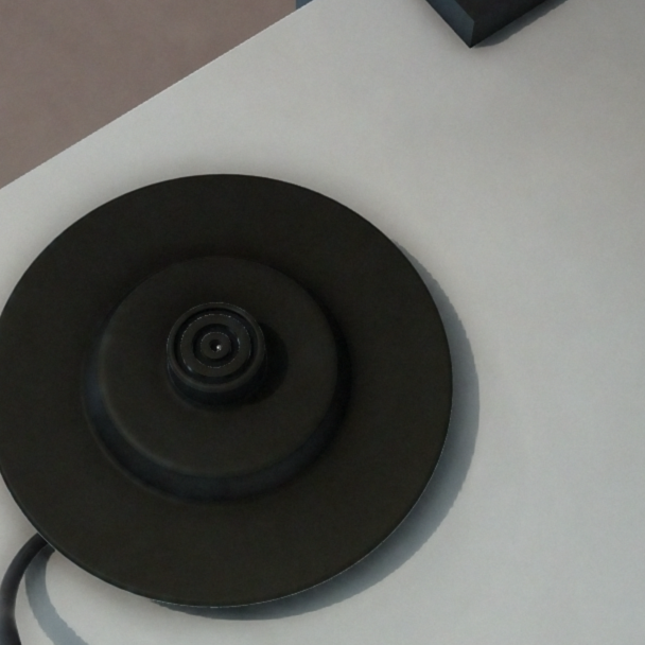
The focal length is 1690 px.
How much farther than the black power cable near 19,563 is the point at 375,67 from the camera? In m, please. Digits only.
0.091

How much farther than the point at 577,577 is the point at 82,55 from the camera? In m, please. Digits only.
0.973

Is the point at 174,555 less than 1.1 m out from the lens?
Yes.

What is the true 3D distance from the point at 77,489 to the black power cable near 19,563? In m, please. Digits only.
0.029

So how far away from us is the point at 77,489 in this picture? In m, please. Digits only.
0.530

Estimate how far the point at 577,577 lies from the point at 375,67 in the physical scene. In m, please. Digits only.
0.202

